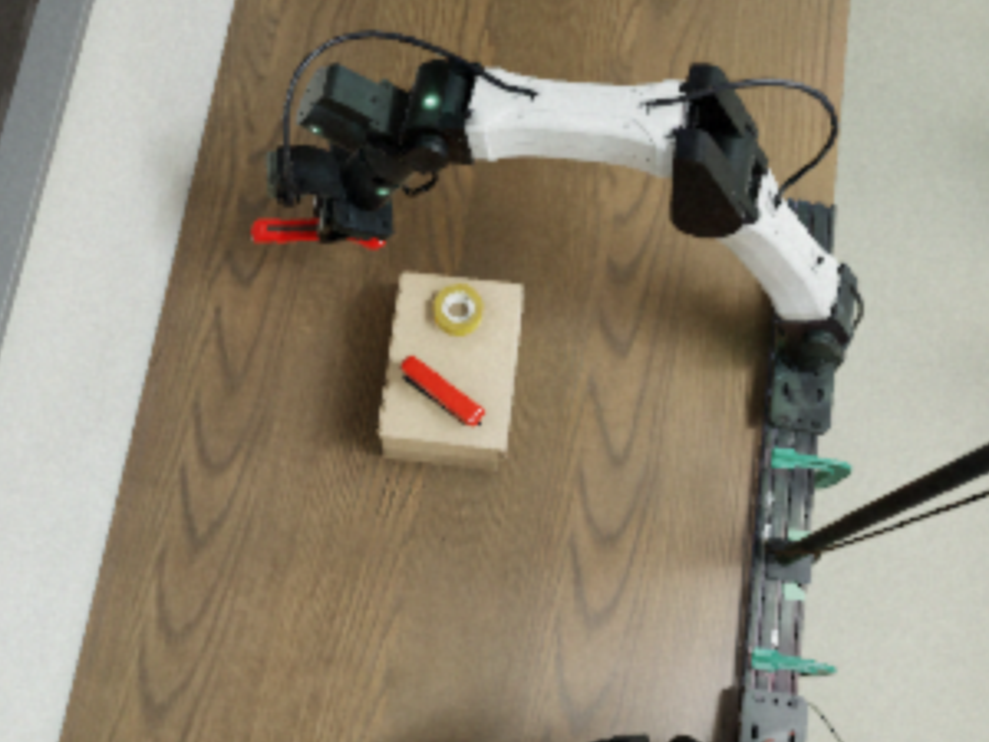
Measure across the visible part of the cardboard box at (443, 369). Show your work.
Actual size ≈ 13.9 cm
Endpoints: (389, 363), (513, 378)
Size in the image = √((513 − 389)² + (378 − 363)²) = 125 px
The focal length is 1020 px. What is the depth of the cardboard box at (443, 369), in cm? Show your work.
Distance = focal length × actual size / size in the image = 1020 × 13.9 / 125 = 113.4 cm
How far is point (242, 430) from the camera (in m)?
1.222
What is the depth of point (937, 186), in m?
2.086
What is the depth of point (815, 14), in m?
1.337
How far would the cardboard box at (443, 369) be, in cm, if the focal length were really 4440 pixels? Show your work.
Distance = focal length × actual size / size in the image = 4440 × 13.9 / 125 = 493.7 cm
